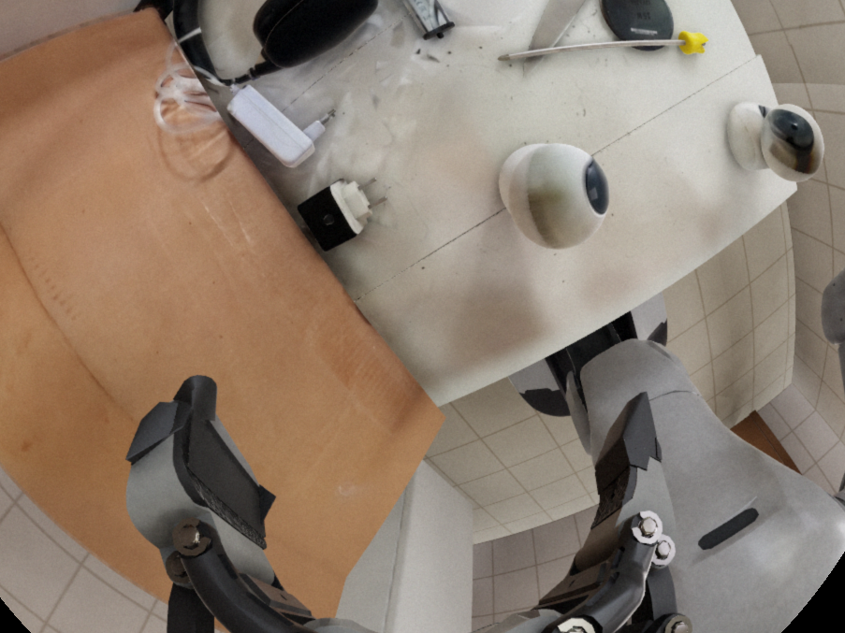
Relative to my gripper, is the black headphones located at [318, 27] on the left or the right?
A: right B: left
B: left
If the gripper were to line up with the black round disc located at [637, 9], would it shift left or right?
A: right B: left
A: right
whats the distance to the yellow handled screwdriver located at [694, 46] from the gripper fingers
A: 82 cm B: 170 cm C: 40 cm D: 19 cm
C: 40 cm
